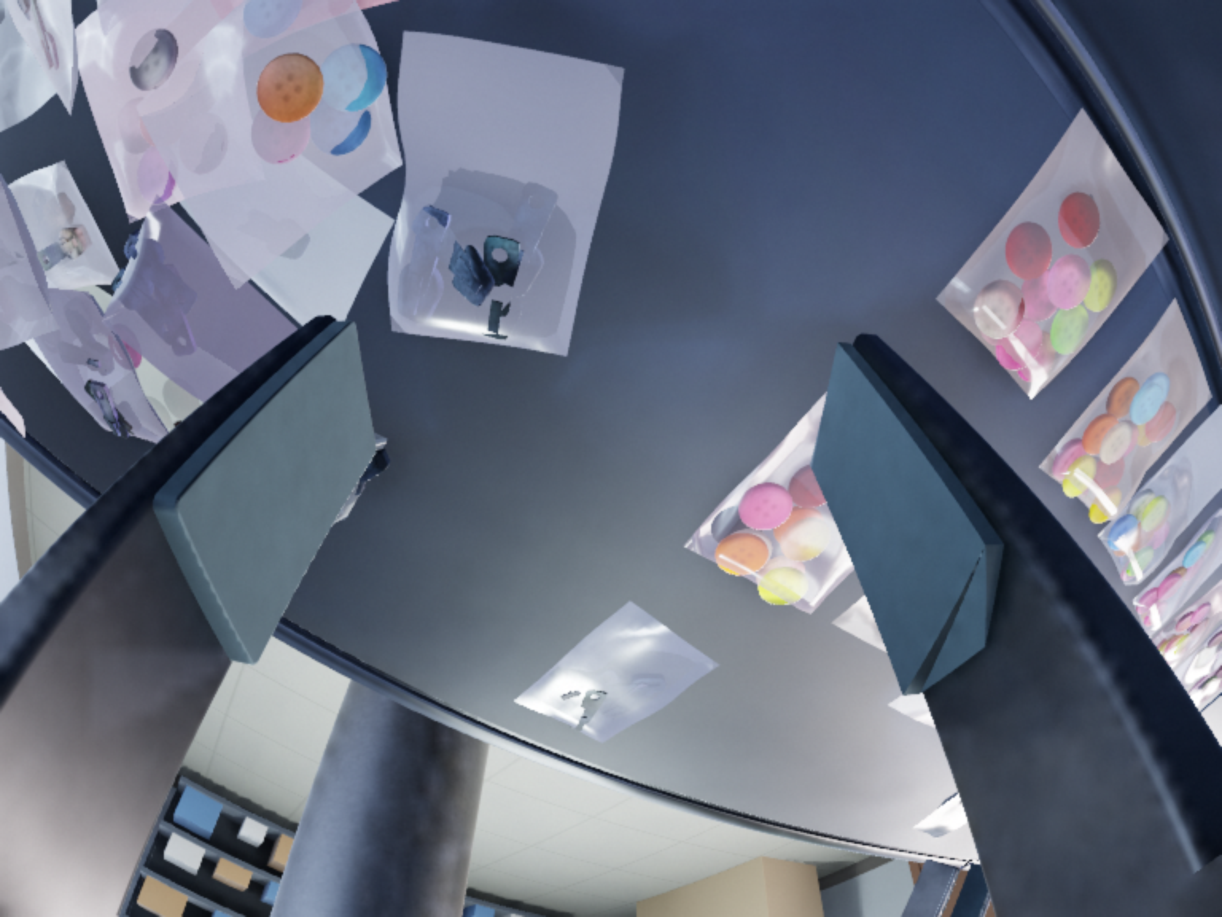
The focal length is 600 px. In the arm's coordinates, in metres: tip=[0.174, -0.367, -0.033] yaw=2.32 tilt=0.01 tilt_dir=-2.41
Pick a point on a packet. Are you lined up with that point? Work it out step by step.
Packet: at (517, 139)
Going straight down, the gripper lands at: (604, 279)
Gap right in the image ≈ -0.019 m
Gap up in the image ≈ 0.033 m
Image right, in the arm's axes = (cos(yaw), sin(yaw)) = (cos(2.32), sin(2.32)) = (-0.681, 0.732)
Image up, in the arm's axes = (-sin(yaw), cos(yaw)) = (-0.732, -0.681)
Move = gap right × image right + gap up × image up = -0.019 × (-0.681, 0.732) + 0.033 × (-0.732, -0.681) = (-0.011, -0.036) m
Target = tip + move = (0.174, -0.367) + (-0.011, -0.036) = (0.163, -0.403) m
Length of the move = √((-0.011)² + (-0.036)²) = 0.038 m
Lined up (within 0.02 m)? 0.038 ≥ 0.02, so no
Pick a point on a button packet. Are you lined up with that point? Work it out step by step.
Button packet: at (1192, 577)
Going straight down, the gripper lands at: (604, 279)
Gap right in the image ≈ 0.265 m
Gap up in the image ≈ -0.091 m
Image right, in the arm's axes = (cos(yaw), sin(yaw)) = (cos(2.32), sin(2.32)) = (-0.681, 0.732)
Image up, in the arm's axes = (-sin(yaw), cos(yaw)) = (-0.732, -0.681)
Move = gap right × image right + gap up × image up = 0.265 × (-0.681, 0.732) + (-0.091) × (-0.732, -0.681) = (-0.114, 0.256) m
Target = tip + move = (0.174, -0.367) + (-0.114, 0.256) = (0.060, -0.111) m
Length of the move = √((-0.114)² + 0.256²) = 0.280 m
Lined up (within 0.02 m)? 0.280 ≥ 0.02, so no
